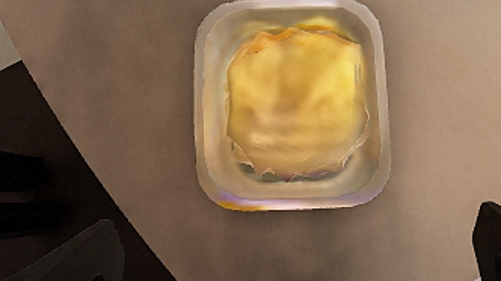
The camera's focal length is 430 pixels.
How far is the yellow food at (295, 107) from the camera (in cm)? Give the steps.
Physical span ≈ 6.5 cm
Opposite edges: (285, 30), (304, 176)
Span in pixels = sqrt((304 - 285)^2 + (176 - 30)^2) = 147 px
Depth = focal length * physical span / span in pixels = 430 * 6.5 / 147 = 19.0 cm
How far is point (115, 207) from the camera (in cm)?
77.9
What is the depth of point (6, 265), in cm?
75.0
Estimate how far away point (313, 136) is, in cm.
17.8
